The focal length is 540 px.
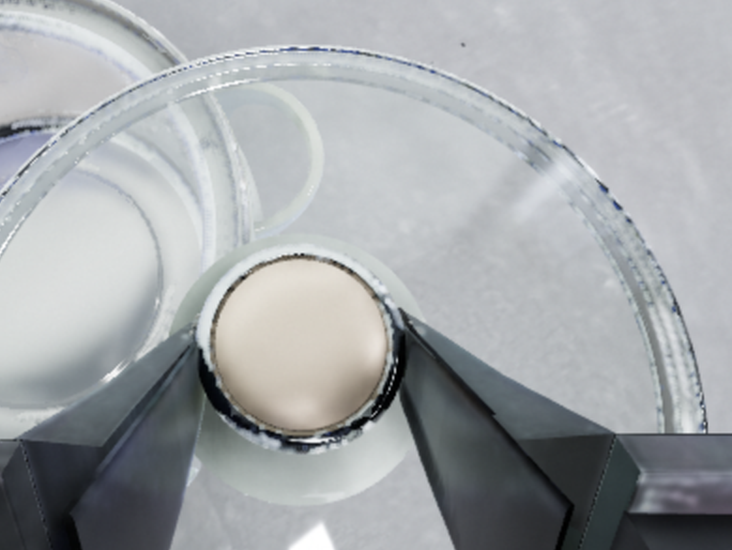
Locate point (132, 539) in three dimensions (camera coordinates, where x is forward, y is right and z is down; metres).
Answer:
(0.081, -0.038, 0.042)

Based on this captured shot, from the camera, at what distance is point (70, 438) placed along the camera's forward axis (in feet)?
0.25

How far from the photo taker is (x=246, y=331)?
0.11 meters

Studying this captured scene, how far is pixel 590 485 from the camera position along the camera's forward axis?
0.224 feet

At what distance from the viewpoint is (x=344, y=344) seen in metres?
0.12

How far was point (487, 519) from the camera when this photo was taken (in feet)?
0.31

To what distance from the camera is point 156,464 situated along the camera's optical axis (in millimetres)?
90

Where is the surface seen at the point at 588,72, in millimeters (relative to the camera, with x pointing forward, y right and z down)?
(402, 141, -139)

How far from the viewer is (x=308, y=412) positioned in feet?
0.37

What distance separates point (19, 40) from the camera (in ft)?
0.73

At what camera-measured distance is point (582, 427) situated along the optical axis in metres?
0.09
